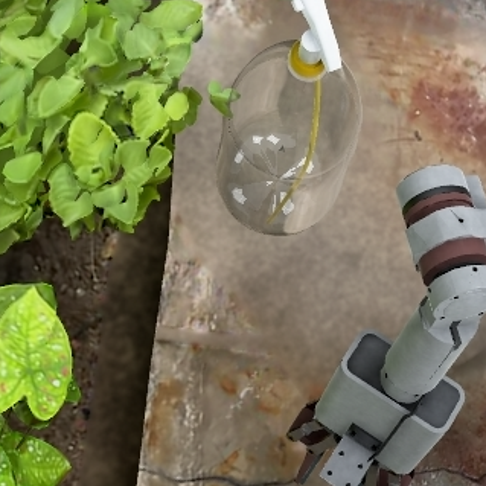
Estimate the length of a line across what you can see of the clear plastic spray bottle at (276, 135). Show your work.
Real size: about 11.4 cm
Opposite edges: (222, 119), (351, 158)
Size in pixels = sqrt((351 - 222)^2 + (158 - 119)^2) = 135 px
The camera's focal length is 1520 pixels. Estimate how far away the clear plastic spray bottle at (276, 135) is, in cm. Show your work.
Depth = focal length * real size / size in pixels = 1520 * 11.4 / 135 = 128.4 cm
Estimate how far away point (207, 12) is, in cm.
153.4
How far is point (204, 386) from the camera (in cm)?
141.4
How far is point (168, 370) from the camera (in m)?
1.41
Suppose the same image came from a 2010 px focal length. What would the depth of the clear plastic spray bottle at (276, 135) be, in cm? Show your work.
Depth = focal length * real size / size in pixels = 2010 * 11.4 / 135 = 169.7 cm
